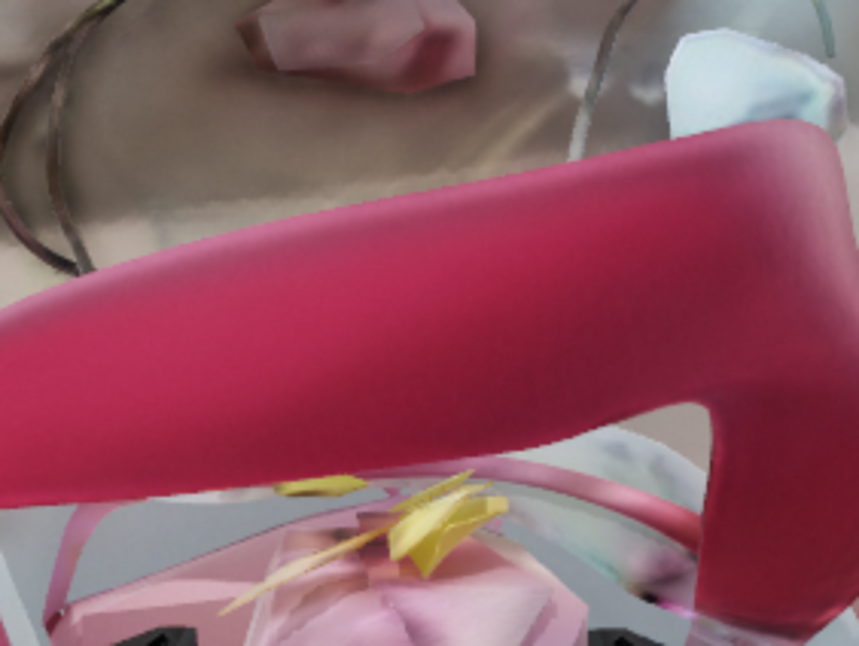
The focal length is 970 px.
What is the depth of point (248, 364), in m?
0.132
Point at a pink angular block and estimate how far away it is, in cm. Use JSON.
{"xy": [327, 31], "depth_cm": 45.1}
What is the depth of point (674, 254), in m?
0.148
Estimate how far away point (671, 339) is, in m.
0.145
